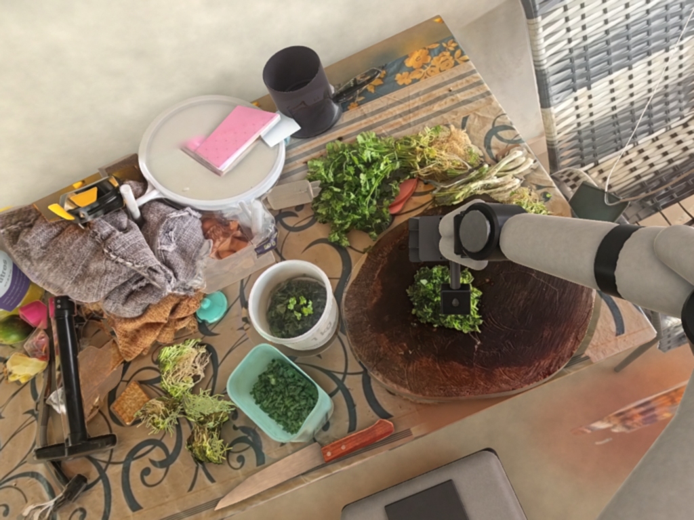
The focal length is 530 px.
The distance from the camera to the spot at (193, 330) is 104.3 centimeters.
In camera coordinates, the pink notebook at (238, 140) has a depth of 108.4 centimeters.
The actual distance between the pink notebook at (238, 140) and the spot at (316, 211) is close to 21.8 centimeters.
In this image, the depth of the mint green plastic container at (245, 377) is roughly 90.2 centimeters.
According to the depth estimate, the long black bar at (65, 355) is 99.8 centimeters from the camera.
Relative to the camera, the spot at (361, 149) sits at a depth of 108.4 centimeters.
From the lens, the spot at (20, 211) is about 104.3 centimeters away.
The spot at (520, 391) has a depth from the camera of 86.0 centimeters.
